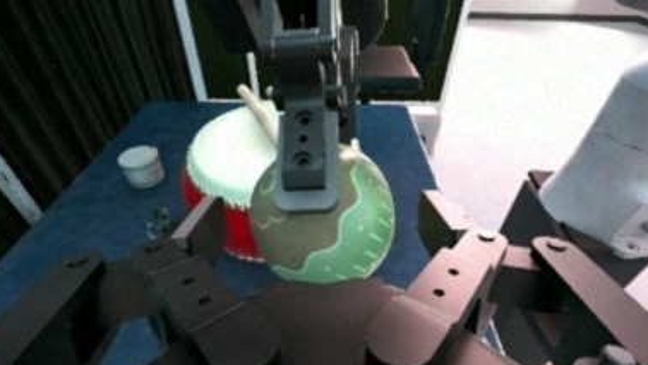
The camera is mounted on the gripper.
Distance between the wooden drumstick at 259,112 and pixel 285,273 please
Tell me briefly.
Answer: Close to 347 millimetres.
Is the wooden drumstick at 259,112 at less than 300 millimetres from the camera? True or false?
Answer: False
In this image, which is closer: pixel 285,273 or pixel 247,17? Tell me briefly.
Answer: Pixel 285,273 sits closer.
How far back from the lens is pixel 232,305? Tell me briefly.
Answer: It's roughly 70 millimetres from the lens.
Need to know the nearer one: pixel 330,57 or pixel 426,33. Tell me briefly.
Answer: Pixel 330,57, it seems.
